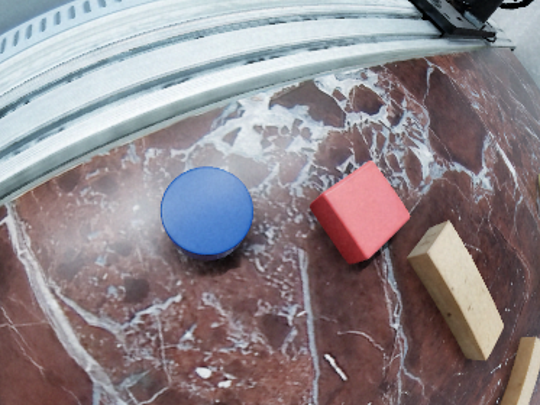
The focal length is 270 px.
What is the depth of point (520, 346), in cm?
9.9
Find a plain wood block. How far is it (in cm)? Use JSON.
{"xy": [452, 282], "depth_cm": 9.3}
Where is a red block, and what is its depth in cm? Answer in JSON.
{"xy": [351, 206], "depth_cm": 9.6}
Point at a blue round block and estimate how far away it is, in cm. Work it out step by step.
Pixel: (220, 224)
Opposite edges: (173, 245), (239, 179)
Apparent size = sqrt((239 - 173)^2 + (245 - 179)^2) = 93 px
True size: about 3.1 cm
Depth = focal length * true size / apparent size = 270 * 3.1 / 93 = 9.0 cm
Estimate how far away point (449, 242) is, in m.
0.100
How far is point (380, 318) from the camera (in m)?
0.098
